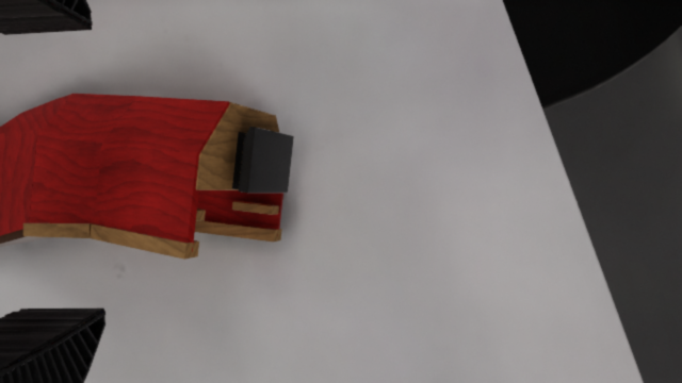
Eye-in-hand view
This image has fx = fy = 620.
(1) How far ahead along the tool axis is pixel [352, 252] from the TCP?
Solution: 0.103 m
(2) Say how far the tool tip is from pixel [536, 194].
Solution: 0.196 m
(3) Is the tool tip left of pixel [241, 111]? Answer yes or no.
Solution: Yes
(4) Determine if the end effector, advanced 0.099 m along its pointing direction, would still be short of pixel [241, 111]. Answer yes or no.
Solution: No
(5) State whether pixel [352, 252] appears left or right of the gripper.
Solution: Right
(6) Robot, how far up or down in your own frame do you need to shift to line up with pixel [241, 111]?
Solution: Up 0.022 m
